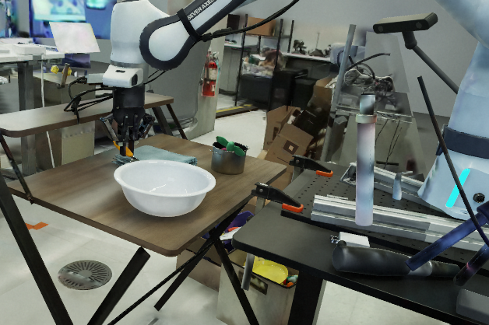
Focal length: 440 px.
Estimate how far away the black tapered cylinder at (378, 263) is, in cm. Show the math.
Actual size ~ 17.9 cm
Opposite edges: (332, 253), (438, 276)
Size in the image = sqrt((438 - 332)**2 + (276 - 253)**2) = 108 px
Depth = focal length * actual size / size in the image = 440 * 17.9 / 108 = 72.9 cm
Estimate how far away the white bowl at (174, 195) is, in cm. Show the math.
Actual size ~ 17.2 cm
Opposite edges: (121, 185), (210, 191)
Size in the image = sqrt((210 - 121)**2 + (191 - 185)**2) = 89 px
Depth = focal length * actual size / size in the image = 440 * 17.2 / 89 = 85.0 cm
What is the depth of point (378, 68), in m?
2.117
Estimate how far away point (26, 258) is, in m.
0.951
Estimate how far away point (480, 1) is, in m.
0.685
